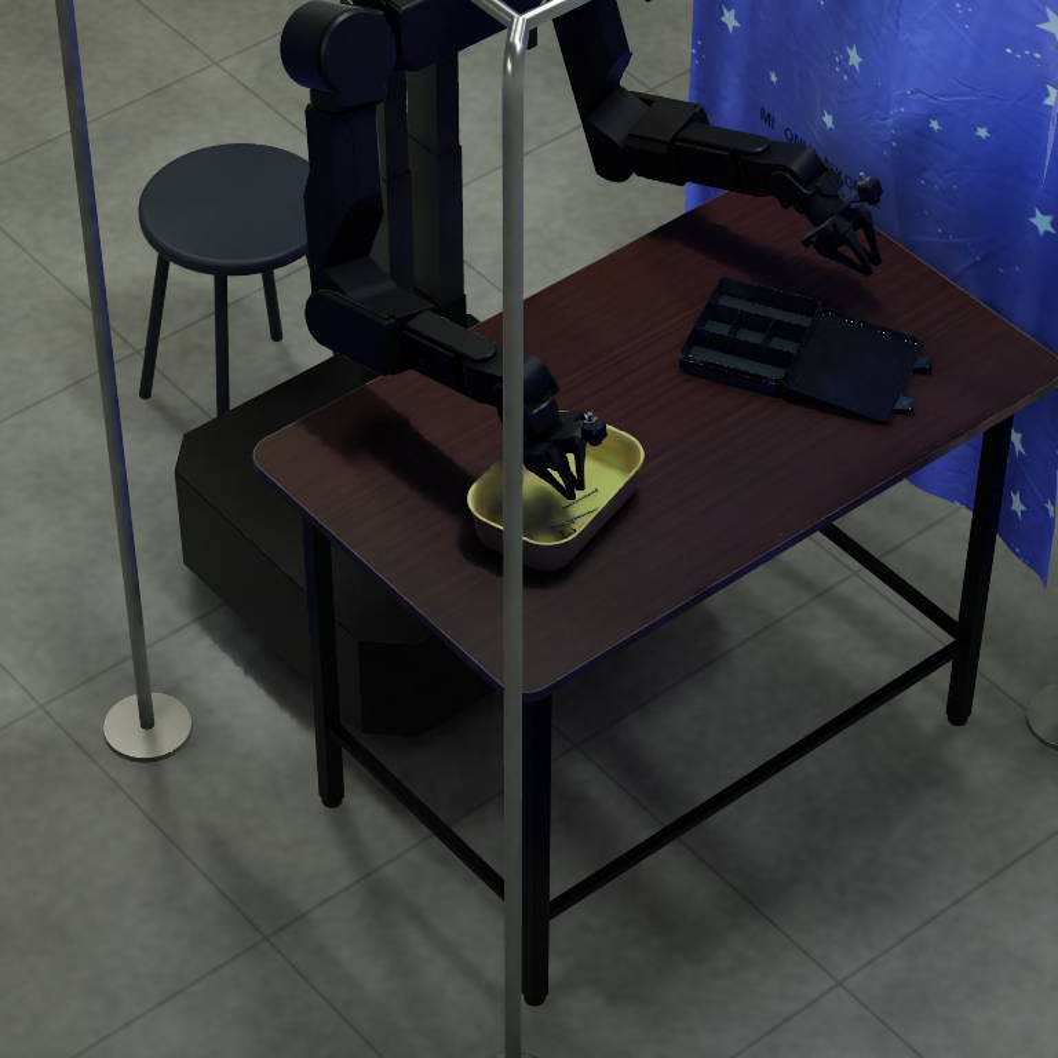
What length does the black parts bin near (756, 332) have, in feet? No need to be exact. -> 1
